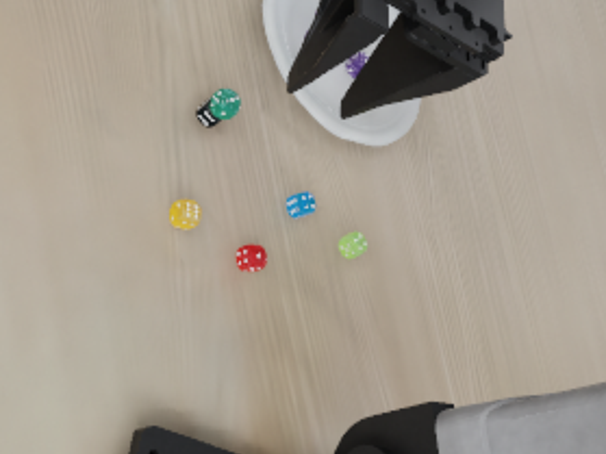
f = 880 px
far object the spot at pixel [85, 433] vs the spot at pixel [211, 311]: The spot at pixel [211, 311]
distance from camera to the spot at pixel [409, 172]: 682mm
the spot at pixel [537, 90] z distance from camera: 845mm
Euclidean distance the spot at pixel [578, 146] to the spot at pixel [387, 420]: 537mm
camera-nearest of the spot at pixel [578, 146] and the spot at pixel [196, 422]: The spot at pixel [196, 422]
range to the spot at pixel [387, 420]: 401mm
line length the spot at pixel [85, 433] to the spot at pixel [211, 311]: 111mm
